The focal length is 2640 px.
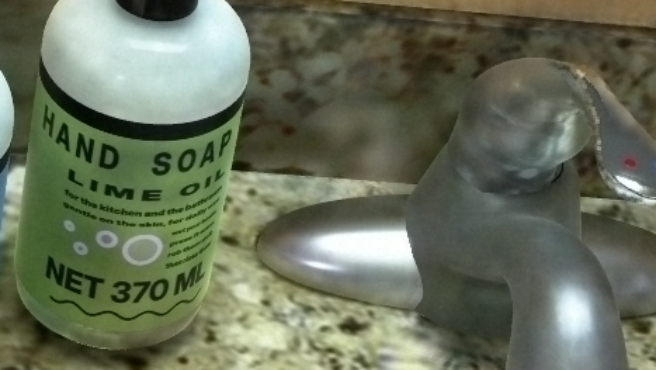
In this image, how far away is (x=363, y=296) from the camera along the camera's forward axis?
0.936 metres

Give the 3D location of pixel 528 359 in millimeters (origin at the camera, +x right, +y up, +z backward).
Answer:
(63, -54, -825)

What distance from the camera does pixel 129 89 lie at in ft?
2.687

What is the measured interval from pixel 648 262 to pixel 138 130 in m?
0.224

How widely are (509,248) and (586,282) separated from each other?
0.041 meters

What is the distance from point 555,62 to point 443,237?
7.8 cm

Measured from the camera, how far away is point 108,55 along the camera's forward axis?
2.691ft

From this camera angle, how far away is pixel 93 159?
83.7 centimetres

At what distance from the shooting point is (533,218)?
884 mm

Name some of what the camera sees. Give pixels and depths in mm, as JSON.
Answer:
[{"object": "green soap pump bottle", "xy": [94, 269], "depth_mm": 863}, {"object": "tap handle", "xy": [503, 135], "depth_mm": 891}]

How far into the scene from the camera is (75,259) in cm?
86.3

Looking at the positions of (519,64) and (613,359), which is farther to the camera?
(519,64)

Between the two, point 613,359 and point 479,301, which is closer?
point 613,359

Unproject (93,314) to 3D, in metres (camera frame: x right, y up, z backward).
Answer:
(-0.078, -0.043, -0.875)

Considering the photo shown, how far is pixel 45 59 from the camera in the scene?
83.7cm

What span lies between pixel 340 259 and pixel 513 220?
7.6 cm

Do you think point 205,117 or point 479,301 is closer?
point 205,117

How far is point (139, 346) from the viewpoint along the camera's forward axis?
2.916 feet
